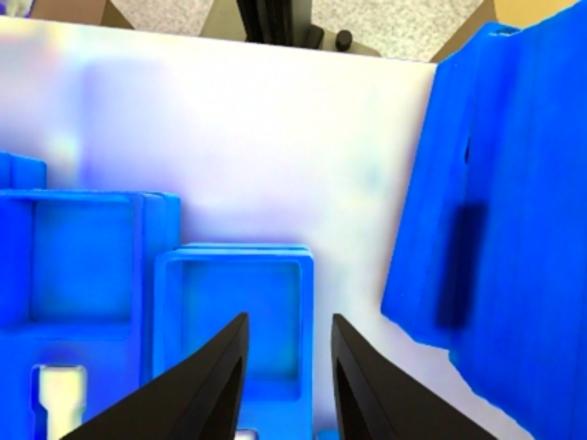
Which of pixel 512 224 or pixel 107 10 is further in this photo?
pixel 107 10

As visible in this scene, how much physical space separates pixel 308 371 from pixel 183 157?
0.485 ft

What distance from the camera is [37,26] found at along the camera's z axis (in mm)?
201

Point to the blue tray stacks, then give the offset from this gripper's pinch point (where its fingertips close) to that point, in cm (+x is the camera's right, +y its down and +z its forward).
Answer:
(435,167), offset (7.9, -6.8, 5.1)

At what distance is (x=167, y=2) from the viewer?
3.155 feet

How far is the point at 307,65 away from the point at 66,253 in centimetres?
18.2

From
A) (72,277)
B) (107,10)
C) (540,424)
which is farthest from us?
(107,10)

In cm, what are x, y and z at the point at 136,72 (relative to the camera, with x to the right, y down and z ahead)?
(-10.1, -9.5, 19.8)

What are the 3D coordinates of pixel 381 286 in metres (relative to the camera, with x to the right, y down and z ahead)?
(0.057, 0.043, 0.193)

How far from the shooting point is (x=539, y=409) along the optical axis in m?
0.104

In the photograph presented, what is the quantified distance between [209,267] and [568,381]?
160 mm

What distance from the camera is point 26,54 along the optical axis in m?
0.201

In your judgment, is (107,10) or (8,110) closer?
(8,110)

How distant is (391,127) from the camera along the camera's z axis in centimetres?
19.3

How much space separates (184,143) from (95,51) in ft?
0.271

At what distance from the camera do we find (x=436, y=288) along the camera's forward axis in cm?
14.3

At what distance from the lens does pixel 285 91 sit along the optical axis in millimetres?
195

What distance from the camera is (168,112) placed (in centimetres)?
19.8
